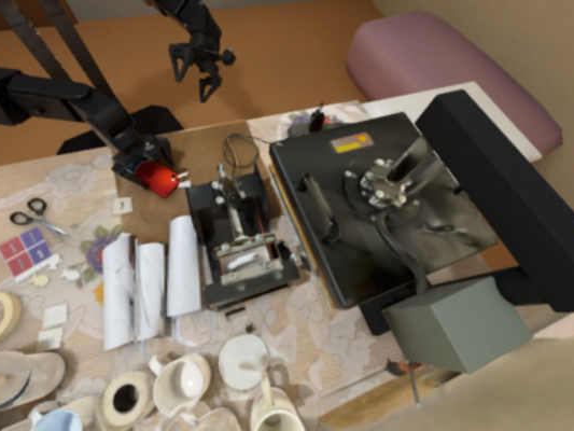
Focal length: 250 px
Estimate the distance from the camera to the scissors at x=42, y=222.
Options: 3.5 inches | 22.6 inches | 12.2 inches | 6.6 inches
22.6 inches
Check whether the distance from the camera to the black mug heat press at x=252, y=267 is below 8 inches.
Options: Yes | No
No
closest to cam between pixel x=186, y=139 and the black flat heat press at x=392, y=206?
Options: pixel x=186, y=139 | the black flat heat press at x=392, y=206
the black flat heat press at x=392, y=206
Of the white mug at x=187, y=379 and pixel x=503, y=310, which is a longer way from the camera?
Options: the white mug at x=187, y=379 | pixel x=503, y=310
the white mug at x=187, y=379
Which is closer to where the photo was taken from, the white paper roll at x=117, y=255 or pixel x=474, y=158?
Options: pixel x=474, y=158 | the white paper roll at x=117, y=255
pixel x=474, y=158
